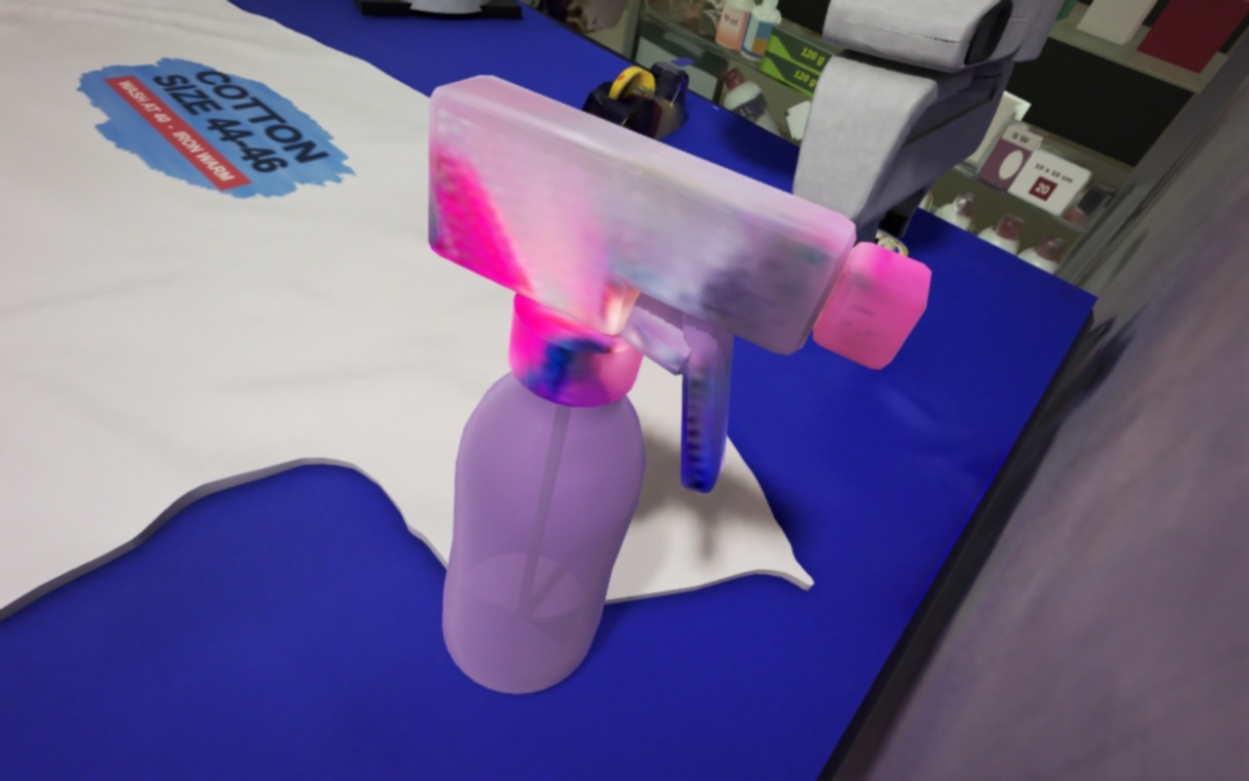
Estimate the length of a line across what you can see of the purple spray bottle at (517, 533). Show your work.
Real size ≈ 4.5 cm
Opposite edges: (453, 520), (617, 554)
Apparent size = √((617 − 453)² + (554 − 520)²) = 167 px
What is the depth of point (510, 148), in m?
0.108
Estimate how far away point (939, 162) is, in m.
0.357
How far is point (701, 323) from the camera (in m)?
0.114
